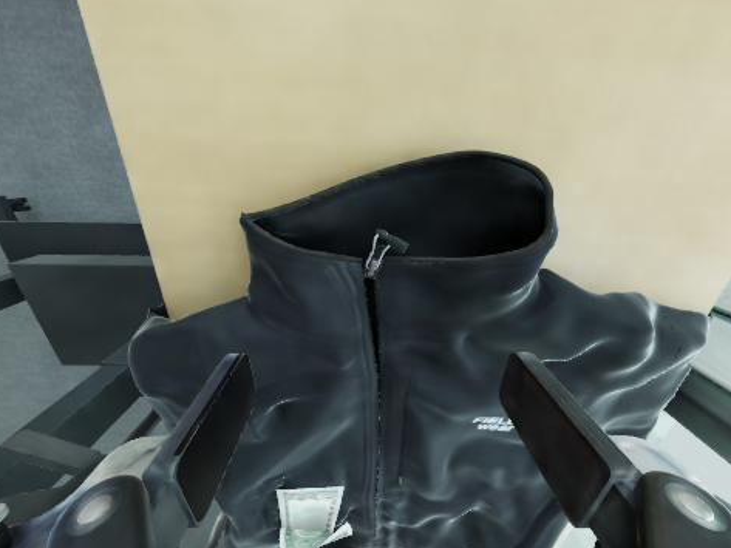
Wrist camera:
In this image, which is closer: point 433,416 or the folded dollar bill at 305,507?
point 433,416
Relative to the camera, is point 317,258 nearer than point 571,409? (yes/no)
no
Say the depth of point 642,270. In cm, please. Number only.
21.7
How far is point 591,164 from me, looking through this camera (cm)? Number only.
18.7
So how far is point 571,409 from the folded dollar bill at 305,507 (cm)? Number only.
32.8
Is point 363,400 further away from the camera than point 36,33? (yes/no)
no
How far apart, point to point, are point 591,164 and point 363,400 (cm)? Number only.
24.8
